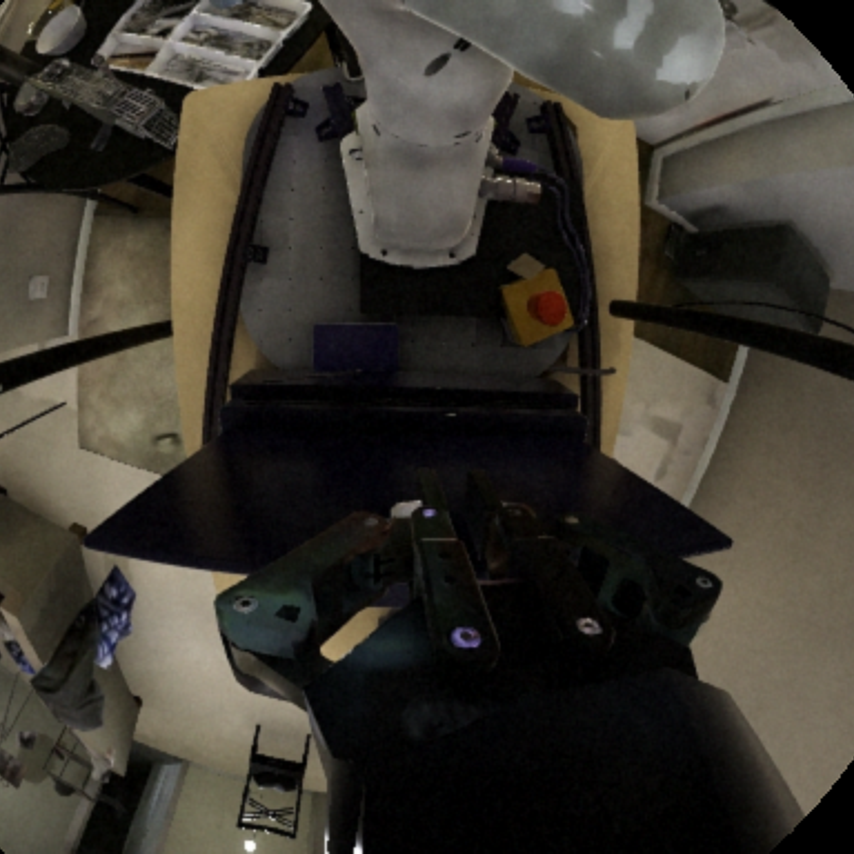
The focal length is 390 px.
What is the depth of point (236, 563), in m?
0.173
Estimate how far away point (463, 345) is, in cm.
50.6
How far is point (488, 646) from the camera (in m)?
0.061
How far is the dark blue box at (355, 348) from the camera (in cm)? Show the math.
Physical size ≈ 10.2 cm
Edge pixels: (314, 348), (398, 348)
Size in the image = 398 - 314 = 84 px
Distance = focal length · physical size / size in the image = 390 · 10.2 / 84 = 47.4 cm
